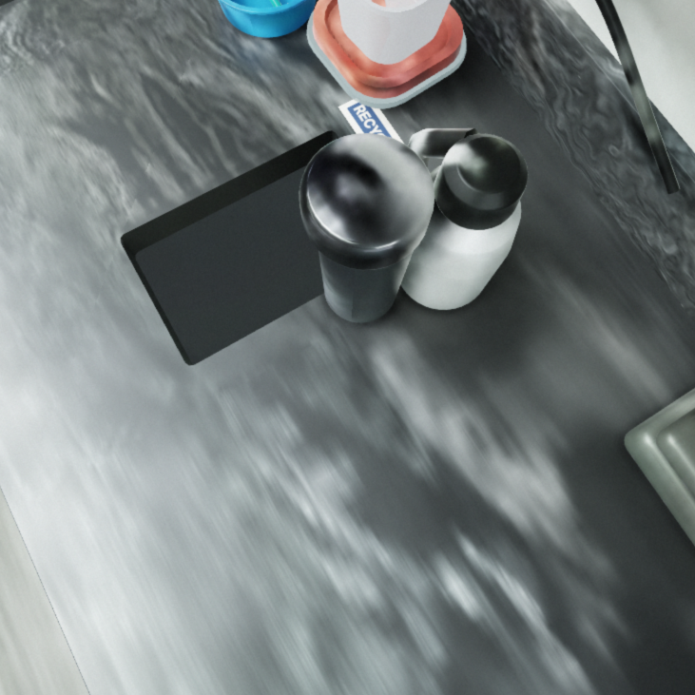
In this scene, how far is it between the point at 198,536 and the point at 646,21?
0.532 m

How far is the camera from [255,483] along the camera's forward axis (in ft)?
1.547

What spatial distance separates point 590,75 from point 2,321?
0.556 metres

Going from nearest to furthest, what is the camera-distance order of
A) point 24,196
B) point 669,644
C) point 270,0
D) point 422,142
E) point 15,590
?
point 422,142, point 669,644, point 24,196, point 270,0, point 15,590

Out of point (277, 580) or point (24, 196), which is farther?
point (24, 196)

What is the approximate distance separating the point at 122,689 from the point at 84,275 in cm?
34.6

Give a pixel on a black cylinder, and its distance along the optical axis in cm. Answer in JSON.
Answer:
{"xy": [373, 202], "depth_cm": 32.4}

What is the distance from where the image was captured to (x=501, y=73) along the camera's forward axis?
0.573 metres

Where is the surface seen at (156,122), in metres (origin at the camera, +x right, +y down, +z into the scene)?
(-0.190, -0.224, 0.554)

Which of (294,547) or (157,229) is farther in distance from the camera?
(157,229)

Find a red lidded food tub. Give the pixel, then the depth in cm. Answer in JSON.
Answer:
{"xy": [339, 52], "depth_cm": 50.8}

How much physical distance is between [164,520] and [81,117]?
0.399 m

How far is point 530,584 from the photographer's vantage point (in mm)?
455

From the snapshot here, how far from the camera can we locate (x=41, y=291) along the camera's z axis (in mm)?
510

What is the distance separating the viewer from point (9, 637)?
4.058 ft

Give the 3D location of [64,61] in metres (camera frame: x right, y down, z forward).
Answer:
(-0.290, -0.293, 0.569)

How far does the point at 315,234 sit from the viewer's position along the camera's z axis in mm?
336

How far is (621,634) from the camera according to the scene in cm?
44.7

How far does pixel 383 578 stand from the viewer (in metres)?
0.455
